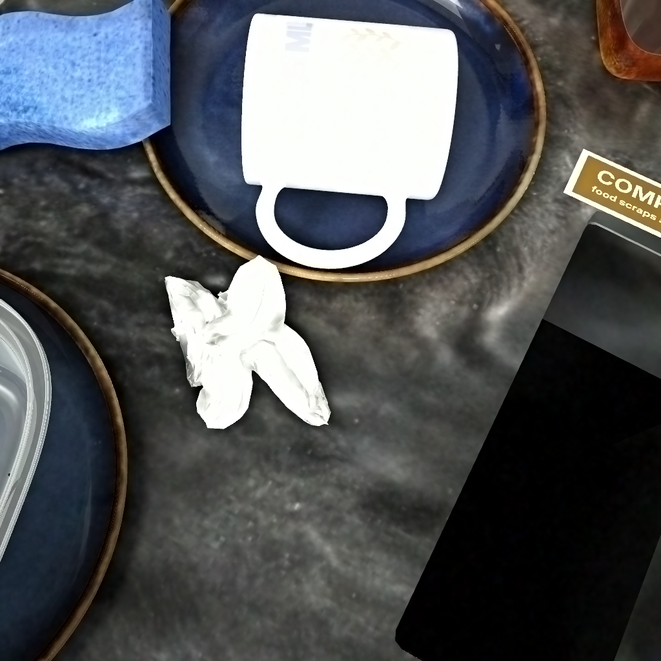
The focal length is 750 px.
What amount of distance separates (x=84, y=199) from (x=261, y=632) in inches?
9.34

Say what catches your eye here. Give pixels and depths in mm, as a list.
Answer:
- crumpled white paper towel (279, 353): 363 mm
- white printed mug (399, 88): 333 mm

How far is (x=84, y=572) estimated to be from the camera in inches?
12.73

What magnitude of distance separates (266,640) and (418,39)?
0.916 ft

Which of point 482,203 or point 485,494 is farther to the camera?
point 485,494

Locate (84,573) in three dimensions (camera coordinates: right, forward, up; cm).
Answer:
(-10.5, 32.3, -10.4)

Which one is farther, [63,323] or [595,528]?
[595,528]

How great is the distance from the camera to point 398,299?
1.290ft

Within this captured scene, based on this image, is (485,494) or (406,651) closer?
(406,651)

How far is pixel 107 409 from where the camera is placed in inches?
13.55

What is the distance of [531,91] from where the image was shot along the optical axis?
0.41 meters

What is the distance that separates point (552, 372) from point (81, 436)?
0.65m

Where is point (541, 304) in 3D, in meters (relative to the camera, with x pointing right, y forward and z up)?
(0.111, 0.397, 0.014)

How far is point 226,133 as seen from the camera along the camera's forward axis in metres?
0.41

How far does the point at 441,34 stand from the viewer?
347 mm

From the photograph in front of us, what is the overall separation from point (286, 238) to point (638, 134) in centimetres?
22.2

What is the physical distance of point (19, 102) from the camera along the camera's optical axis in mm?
378

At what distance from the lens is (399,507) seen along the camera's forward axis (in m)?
0.36
